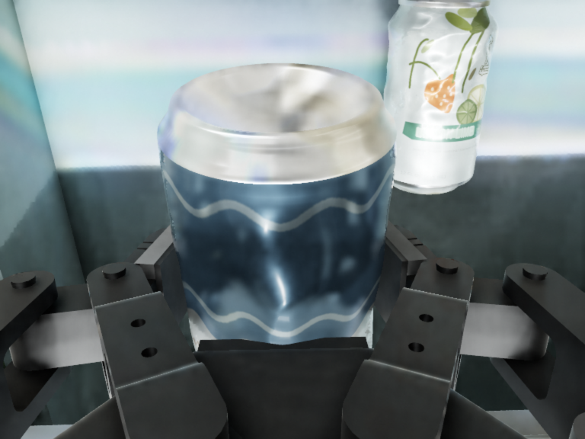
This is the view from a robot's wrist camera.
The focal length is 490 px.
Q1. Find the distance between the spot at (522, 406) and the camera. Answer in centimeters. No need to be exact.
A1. about 51 centimeters

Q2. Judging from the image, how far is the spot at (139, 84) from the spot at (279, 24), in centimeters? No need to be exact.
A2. about 11 centimeters

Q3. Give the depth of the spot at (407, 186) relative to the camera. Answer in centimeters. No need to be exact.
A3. about 33 centimeters

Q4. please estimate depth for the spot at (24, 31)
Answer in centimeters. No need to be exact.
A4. about 33 centimeters

